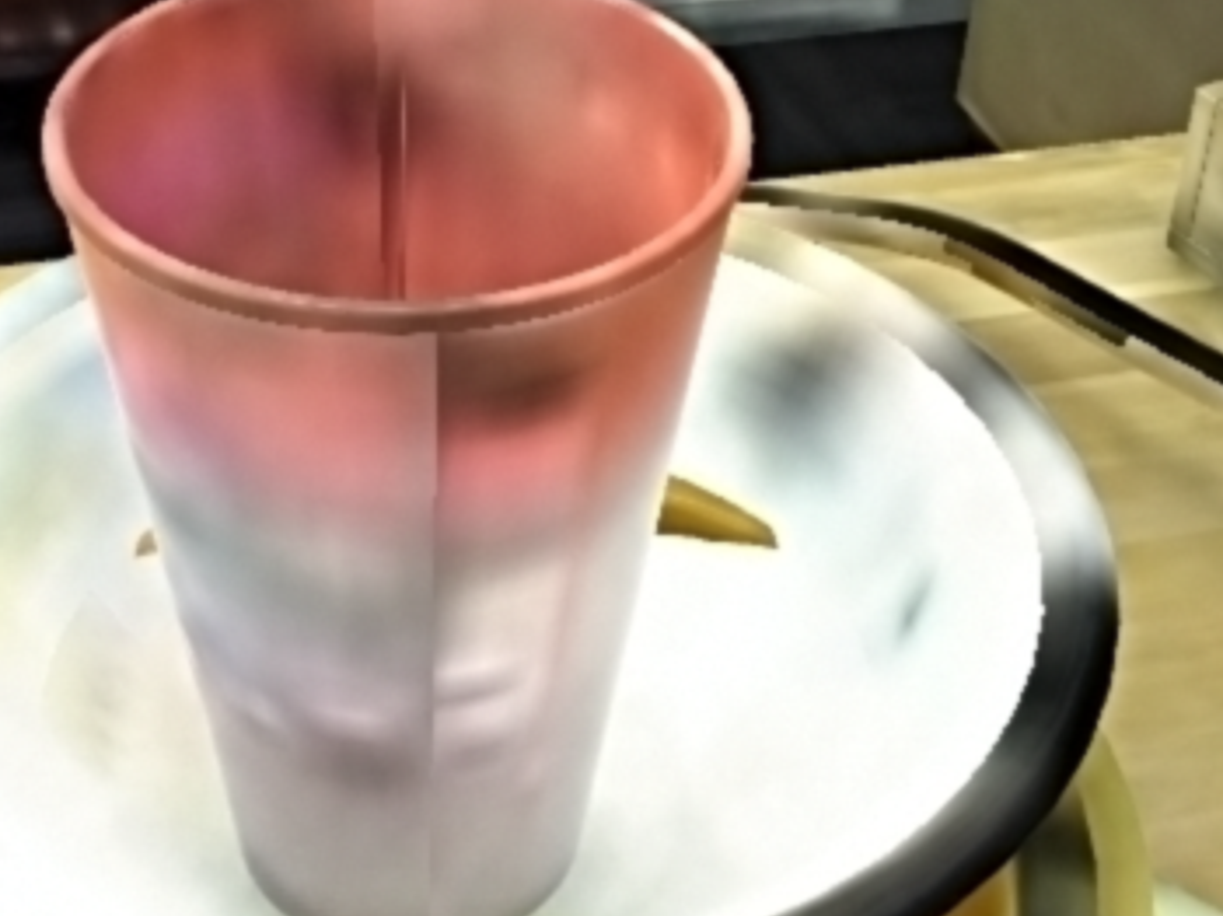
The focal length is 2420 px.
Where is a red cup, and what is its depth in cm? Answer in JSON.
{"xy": [358, 281], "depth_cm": 34.0}
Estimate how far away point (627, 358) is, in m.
0.273
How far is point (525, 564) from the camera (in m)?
0.287
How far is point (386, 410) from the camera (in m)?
0.264
